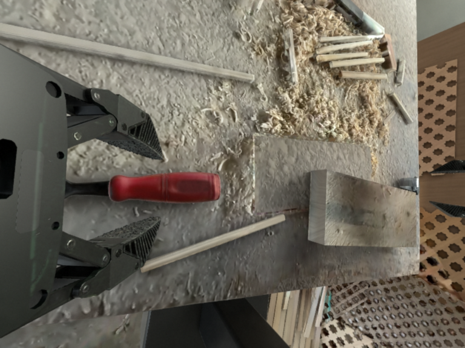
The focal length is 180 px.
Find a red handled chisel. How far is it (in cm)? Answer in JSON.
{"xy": [207, 188], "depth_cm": 21.7}
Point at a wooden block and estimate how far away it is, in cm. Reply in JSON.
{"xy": [365, 209], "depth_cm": 33.4}
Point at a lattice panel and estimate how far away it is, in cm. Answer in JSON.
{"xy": [344, 289], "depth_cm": 118.1}
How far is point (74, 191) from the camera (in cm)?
17.2
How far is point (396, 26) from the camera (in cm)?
50.4
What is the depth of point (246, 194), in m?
0.268
